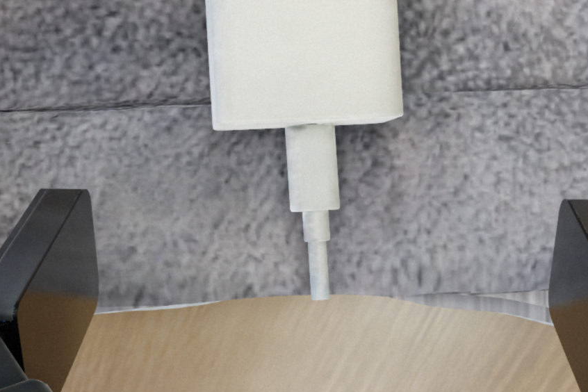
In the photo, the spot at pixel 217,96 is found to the left of the gripper.
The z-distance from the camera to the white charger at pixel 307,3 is 18.5 cm.
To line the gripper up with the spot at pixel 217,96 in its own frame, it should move 2.1 cm left and 1.3 cm up.
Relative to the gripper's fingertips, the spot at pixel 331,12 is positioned 0.1 cm right, 2.7 cm up and 3.6 cm forward.
